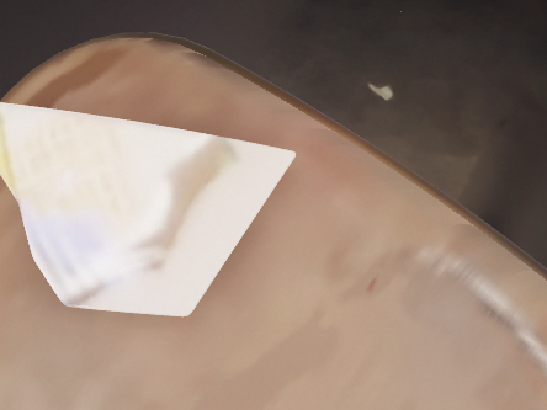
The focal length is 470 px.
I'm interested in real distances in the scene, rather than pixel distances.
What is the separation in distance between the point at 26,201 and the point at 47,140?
0.018 metres

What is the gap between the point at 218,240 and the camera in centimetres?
10.9

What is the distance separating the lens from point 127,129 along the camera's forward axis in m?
0.119

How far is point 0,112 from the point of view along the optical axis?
12.2 centimetres

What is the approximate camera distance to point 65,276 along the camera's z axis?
0.106 m

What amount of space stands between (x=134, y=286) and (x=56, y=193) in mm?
34

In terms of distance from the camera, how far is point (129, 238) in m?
0.109

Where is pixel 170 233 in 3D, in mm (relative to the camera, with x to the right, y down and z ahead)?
(-24, 7, 110)

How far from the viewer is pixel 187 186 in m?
0.114

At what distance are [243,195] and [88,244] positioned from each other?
40 mm

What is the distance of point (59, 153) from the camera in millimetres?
117

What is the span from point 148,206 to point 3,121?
5.6 cm

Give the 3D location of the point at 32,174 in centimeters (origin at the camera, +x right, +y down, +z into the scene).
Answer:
(-6.5, -0.9, 11.5)

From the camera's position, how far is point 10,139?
11.9 cm

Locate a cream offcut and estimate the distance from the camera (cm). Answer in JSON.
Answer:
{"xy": [123, 243], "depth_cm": 10.9}
